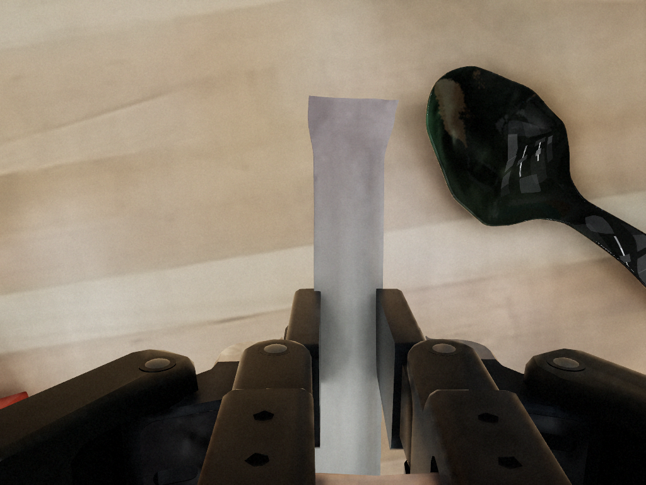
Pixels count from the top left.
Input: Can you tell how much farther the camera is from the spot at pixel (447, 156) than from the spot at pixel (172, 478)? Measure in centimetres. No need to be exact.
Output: 14
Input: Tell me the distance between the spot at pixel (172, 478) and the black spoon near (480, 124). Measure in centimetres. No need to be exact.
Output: 19
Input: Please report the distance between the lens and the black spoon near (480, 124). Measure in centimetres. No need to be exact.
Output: 24
